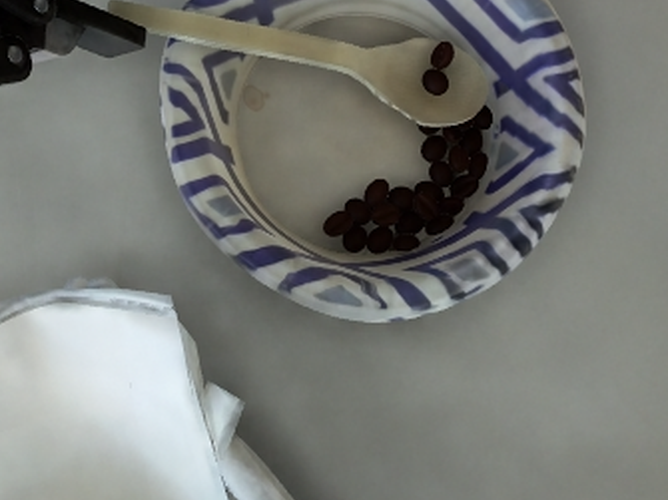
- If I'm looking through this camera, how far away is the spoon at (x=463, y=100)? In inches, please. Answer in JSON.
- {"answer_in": 16.7}
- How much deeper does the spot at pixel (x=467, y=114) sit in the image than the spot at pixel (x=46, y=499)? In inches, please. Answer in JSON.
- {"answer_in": 3.7}
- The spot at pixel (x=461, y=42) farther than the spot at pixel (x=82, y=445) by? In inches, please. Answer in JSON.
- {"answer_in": 4.6}
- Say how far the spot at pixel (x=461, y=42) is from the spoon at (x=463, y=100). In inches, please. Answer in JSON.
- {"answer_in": 1.0}
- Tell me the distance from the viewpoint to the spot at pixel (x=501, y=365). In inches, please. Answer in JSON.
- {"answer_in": 16.6}
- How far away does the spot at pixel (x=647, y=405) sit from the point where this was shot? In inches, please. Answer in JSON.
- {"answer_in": 16.8}
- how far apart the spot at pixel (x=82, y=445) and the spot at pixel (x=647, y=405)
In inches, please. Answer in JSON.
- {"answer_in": 8.8}
